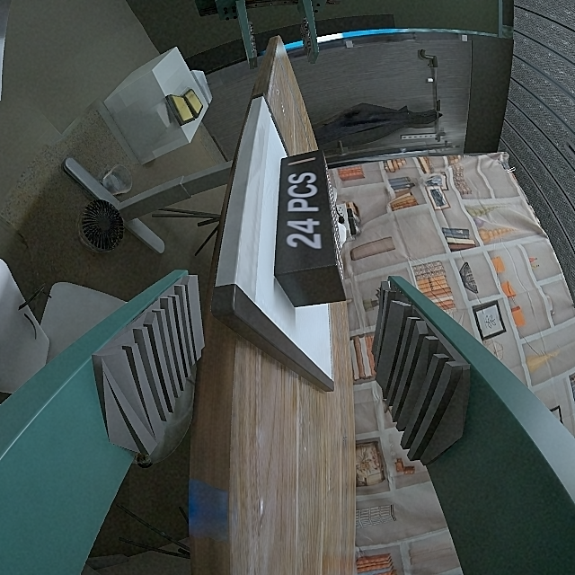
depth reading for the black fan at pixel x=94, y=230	82.8 cm
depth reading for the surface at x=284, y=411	18.7 cm
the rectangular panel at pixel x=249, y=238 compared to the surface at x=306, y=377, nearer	the rectangular panel at pixel x=249, y=238
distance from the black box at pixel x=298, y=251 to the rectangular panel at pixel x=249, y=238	4.3 cm
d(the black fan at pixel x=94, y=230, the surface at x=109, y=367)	105.4 cm
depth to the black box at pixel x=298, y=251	17.5 cm
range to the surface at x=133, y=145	109.8 cm
